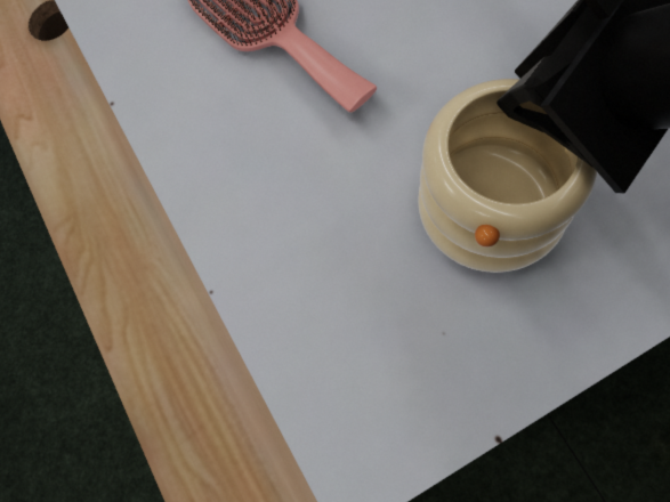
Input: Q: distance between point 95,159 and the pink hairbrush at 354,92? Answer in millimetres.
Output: About 247 mm
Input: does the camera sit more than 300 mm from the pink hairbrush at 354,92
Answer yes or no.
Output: Yes
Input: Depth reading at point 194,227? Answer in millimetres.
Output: About 512 mm
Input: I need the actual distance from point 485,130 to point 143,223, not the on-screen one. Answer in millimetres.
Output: About 291 mm
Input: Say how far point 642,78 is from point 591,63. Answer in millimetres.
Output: About 27 mm
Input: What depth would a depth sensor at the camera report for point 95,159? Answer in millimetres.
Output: About 573 mm
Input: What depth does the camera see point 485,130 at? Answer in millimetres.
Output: About 449 mm
